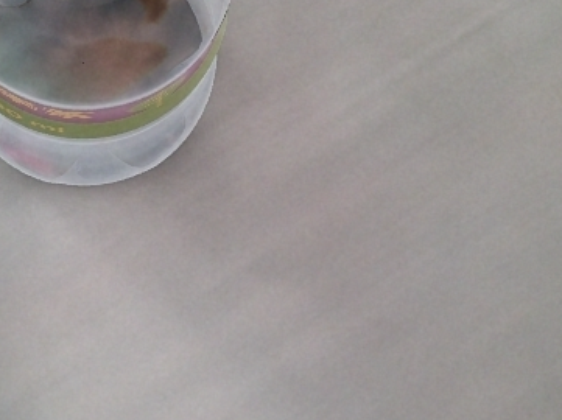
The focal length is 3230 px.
Give me the range from the camera to pixel x=534, y=108. (in centimeters) Tell me briefly.
Maybe 81.3 centimeters.

From this vantage point, how far off is pixel x=347, y=164? (in centimeters) Tell me briefly.
80.8 centimeters, roughly.

What distance is there between pixel x=534, y=108 and pixel x=337, y=28? (in centimeters) Answer in a sentence.
I get 5.4 centimeters.

Quick one: depth of pixel x=427, y=369? (in centimeters) Answer in a sentence.
The camera is 80.5 centimeters from pixel x=427, y=369.

